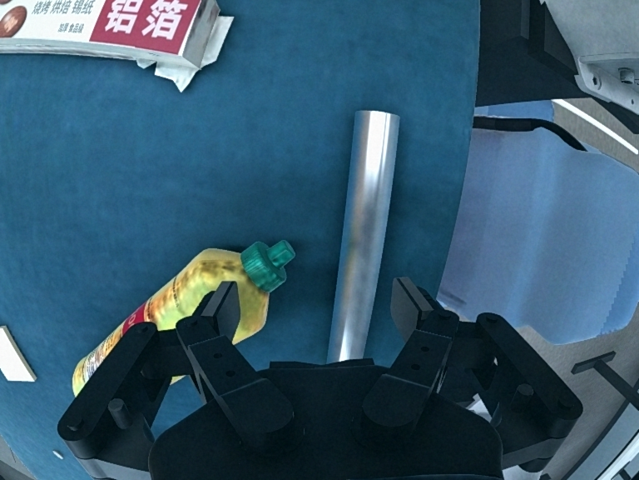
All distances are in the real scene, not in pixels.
how far pixel (30, 290) from pixel (408, 394)
33.9 centimetres
How far is pixel (407, 112) from me, looking through this camera?
19.3 centimetres
Need depth of pixel (46, 264) from the camera.
20.0 centimetres
Could you estimate how far pixel (408, 394) is from the camera?
6.0 centimetres
Checking: how far is pixel (407, 112) from pixel (46, 264)?
32.7 centimetres
Measure the straight-line distance from pixel (59, 335) to pixel (161, 277).
15.9 centimetres
Give me the depth of pixel (161, 277).
21.3 centimetres
Depth of pixel (73, 242) from the viewer?
19.7 centimetres
